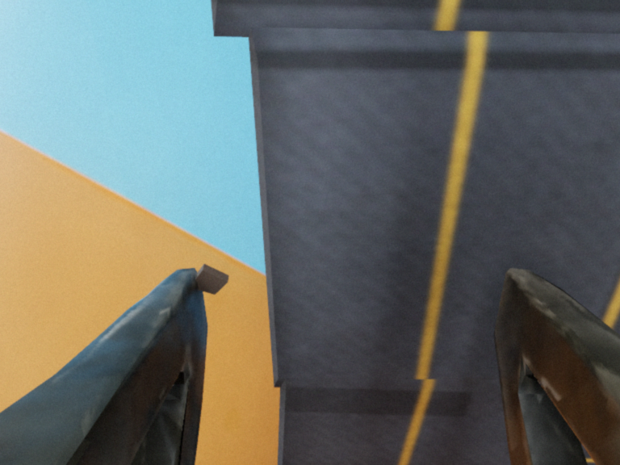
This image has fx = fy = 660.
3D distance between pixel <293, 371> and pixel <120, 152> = 39 cm
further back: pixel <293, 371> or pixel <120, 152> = pixel <120, 152>
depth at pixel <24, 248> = 45 cm
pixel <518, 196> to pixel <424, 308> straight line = 3 cm
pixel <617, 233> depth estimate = 11 cm
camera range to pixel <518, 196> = 10 cm
